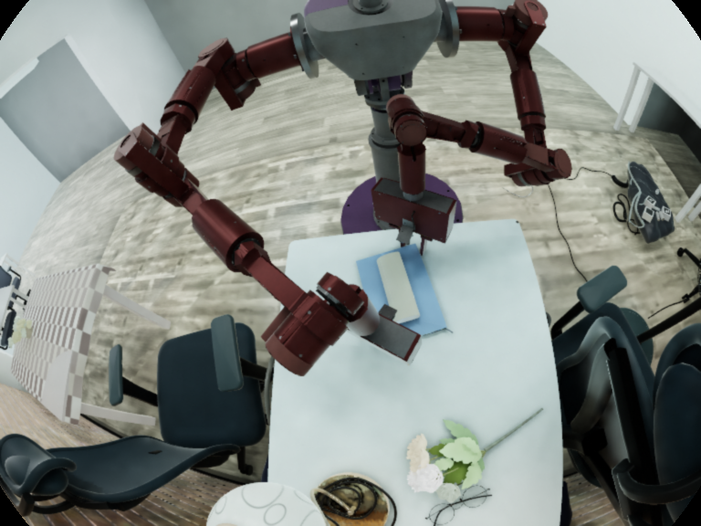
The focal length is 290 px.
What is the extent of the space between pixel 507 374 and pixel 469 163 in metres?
1.61

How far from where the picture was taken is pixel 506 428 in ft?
1.39

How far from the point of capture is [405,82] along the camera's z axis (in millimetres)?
681

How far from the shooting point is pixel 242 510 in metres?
0.19

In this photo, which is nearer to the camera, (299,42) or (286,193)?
(299,42)

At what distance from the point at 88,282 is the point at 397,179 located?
5.015 ft

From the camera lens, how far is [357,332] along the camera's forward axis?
373 mm

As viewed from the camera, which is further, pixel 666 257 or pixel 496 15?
pixel 666 257

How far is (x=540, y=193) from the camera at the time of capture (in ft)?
4.93

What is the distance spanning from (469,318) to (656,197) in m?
1.94

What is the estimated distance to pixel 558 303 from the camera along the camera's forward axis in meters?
1.17

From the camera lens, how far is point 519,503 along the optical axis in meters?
0.34

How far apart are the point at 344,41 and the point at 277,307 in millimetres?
1324

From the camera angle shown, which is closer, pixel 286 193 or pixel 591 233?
pixel 591 233

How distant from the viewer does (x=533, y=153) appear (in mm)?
449

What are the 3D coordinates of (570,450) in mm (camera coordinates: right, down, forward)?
(619, 527, 509)

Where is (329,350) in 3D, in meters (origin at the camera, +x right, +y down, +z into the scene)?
(-0.043, 0.184, 0.585)

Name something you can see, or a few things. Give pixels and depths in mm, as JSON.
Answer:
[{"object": "glasses case", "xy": [399, 301], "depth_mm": 564}, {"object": "dark bag", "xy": [650, 219], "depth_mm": 1017}, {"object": "table", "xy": [67, 306], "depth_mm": 974}, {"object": "black round eyeglasses", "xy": [476, 493], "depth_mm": 372}]
